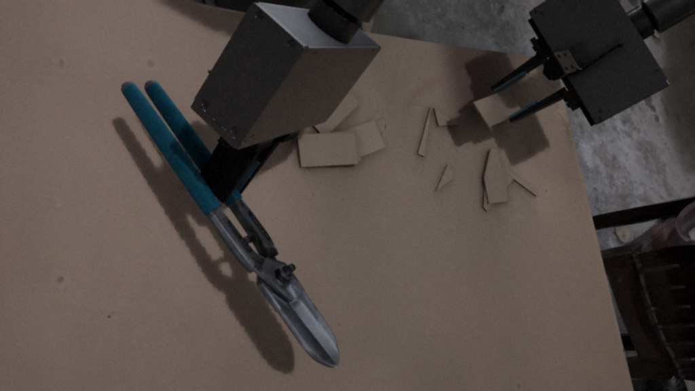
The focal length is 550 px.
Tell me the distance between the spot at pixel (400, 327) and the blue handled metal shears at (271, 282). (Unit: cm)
Roughly 23.2 centimetres.
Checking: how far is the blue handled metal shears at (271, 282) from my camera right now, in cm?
Roughly 42.9 centimetres.
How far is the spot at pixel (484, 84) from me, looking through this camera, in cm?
Roughly 77.8 centimetres.
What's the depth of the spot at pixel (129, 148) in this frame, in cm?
Roughly 50.3 centimetres.
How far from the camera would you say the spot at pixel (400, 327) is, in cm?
Roughly 61.3 centimetres.
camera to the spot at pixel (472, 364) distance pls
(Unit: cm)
Roughly 65.1 centimetres.
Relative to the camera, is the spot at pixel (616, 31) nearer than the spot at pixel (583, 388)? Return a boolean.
True
